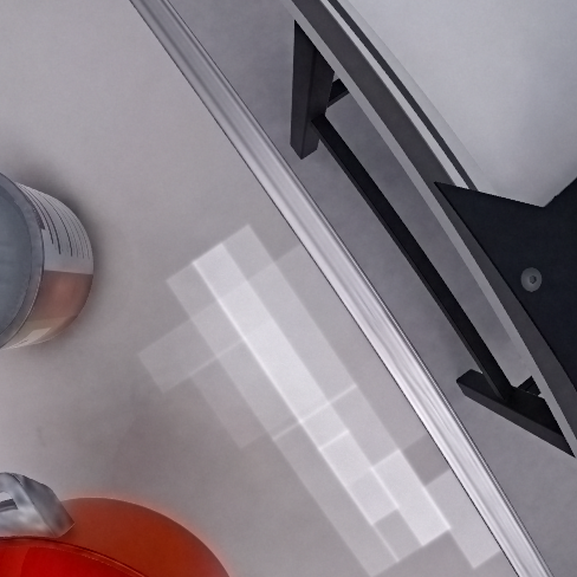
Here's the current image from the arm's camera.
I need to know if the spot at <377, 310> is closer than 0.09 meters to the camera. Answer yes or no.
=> No
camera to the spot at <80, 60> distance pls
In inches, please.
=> Approx. 8.9 inches
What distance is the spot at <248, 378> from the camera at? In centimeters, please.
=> Approx. 22.7 centimeters
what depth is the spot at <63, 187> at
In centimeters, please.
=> Approx. 22.7 centimeters
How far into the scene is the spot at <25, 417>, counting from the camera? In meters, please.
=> Approx. 0.226 meters
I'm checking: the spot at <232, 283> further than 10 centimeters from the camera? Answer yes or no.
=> Yes
